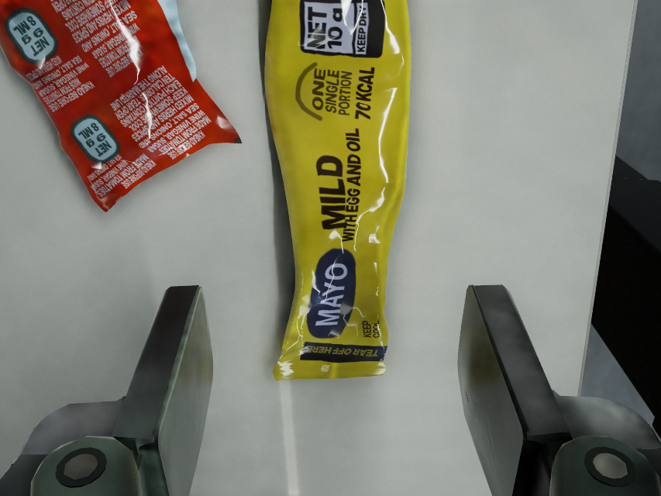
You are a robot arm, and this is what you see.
Operator: Could you estimate how far the point at (413, 359) is from the camera?
Robot: 17.0 centimetres
Operator: Let me know the depth of the red sauce packet at (85, 80).
Robot: 12.9 centimetres
Operator: Could you estimate how far the yellow sauce packet at (341, 84) is from the camera?
Robot: 13.2 centimetres
